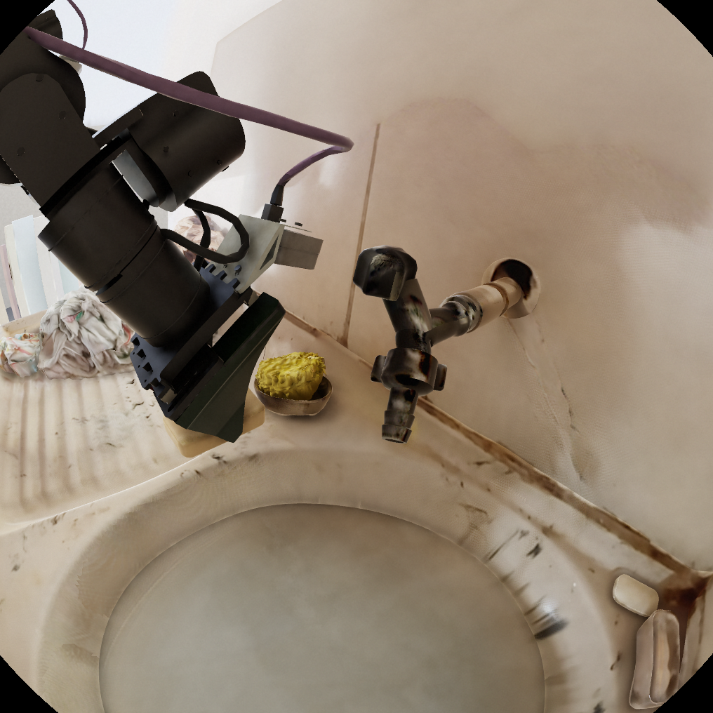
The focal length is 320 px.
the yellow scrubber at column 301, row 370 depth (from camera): 34.5 centimetres
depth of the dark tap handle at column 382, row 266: 14.1 centimetres
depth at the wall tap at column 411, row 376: 13.9 centimetres
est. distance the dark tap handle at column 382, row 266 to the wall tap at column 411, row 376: 5.1 centimetres
